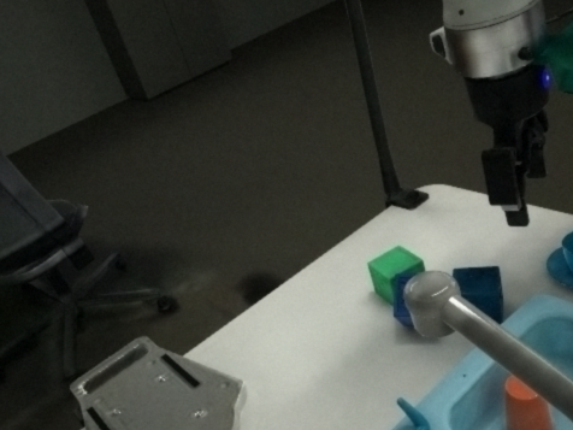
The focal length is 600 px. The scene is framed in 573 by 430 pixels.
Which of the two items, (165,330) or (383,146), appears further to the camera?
(165,330)

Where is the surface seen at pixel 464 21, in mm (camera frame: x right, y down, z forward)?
(156, -169, 526)

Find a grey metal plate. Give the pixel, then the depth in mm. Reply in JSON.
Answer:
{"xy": [165, 408], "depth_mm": 710}

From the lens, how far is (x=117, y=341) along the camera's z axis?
221.6cm

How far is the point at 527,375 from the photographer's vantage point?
0.978 ft

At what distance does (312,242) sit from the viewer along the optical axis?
2.420 meters

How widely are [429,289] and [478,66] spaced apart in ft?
0.949

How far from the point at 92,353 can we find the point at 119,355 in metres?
1.484

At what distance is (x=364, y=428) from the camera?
2.055 ft

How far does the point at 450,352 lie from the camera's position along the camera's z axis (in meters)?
0.684

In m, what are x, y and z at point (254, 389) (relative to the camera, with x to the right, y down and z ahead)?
(-0.039, 0.214, 0.724)

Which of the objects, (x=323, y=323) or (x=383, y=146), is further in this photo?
(x=383, y=146)

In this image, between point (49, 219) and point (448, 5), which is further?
point (49, 219)

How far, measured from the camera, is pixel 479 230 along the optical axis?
0.875m

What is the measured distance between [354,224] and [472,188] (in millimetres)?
502

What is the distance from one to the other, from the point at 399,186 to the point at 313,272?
0.779 ft

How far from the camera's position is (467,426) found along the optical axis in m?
0.526

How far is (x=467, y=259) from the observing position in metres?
0.824
